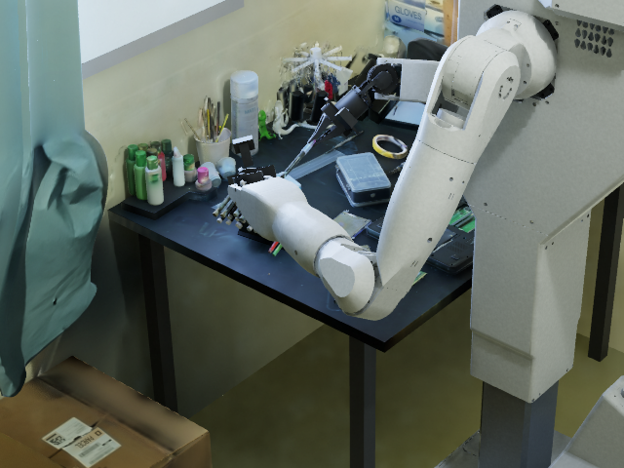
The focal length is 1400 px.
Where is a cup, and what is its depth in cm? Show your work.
Position in the image: (214, 148)
Edges: (196, 144), (228, 146)
Apparent size = √((228 − 196)² + (146 − 144)²) = 32 px
Actual size ≈ 7.8 cm
Distance from the camera = focal length × actual size / apparent size = 1400 × 7.8 / 32 = 341.2 cm
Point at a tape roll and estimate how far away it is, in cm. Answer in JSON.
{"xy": [398, 141], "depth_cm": 345.9}
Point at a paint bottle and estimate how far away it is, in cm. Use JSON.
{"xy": [133, 149], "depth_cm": 318.9}
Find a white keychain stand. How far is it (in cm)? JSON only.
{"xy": [316, 58], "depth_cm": 352.3}
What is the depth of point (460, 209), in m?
3.189
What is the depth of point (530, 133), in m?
2.545
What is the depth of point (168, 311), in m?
3.413
